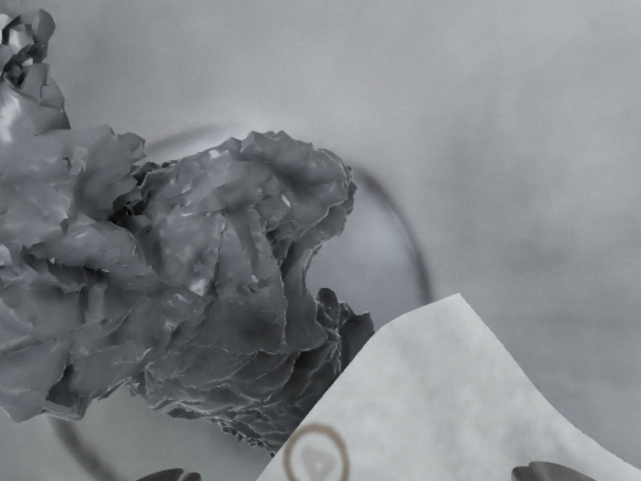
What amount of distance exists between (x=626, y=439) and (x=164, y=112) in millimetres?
208

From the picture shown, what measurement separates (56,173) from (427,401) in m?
0.086

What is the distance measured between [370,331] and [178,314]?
0.096 metres

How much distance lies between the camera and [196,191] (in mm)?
118

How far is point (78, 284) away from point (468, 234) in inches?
6.75

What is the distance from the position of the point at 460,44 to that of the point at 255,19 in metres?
0.069

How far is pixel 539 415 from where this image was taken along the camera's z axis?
11.9 centimetres

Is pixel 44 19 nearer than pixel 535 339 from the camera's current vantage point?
Yes

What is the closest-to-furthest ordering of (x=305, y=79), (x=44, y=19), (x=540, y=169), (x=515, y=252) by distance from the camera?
(x=44, y=19)
(x=540, y=169)
(x=515, y=252)
(x=305, y=79)

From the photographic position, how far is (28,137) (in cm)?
9.2

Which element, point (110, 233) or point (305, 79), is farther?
point (305, 79)

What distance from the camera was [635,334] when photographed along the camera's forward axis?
154 millimetres

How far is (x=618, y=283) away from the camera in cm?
16.1

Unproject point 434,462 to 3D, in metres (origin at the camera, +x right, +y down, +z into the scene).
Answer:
(0.025, 0.048, 0.129)

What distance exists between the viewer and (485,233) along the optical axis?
229 millimetres

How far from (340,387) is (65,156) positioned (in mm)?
73

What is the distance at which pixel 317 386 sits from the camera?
0.593 feet

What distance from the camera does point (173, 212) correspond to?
0.116m

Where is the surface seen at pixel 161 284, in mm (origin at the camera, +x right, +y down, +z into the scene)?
(-32, 9, 123)

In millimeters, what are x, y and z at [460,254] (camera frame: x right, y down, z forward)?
(61, 6, 254)

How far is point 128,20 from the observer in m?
0.182

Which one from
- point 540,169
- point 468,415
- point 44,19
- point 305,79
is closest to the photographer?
point 44,19

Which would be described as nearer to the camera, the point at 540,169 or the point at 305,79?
the point at 540,169
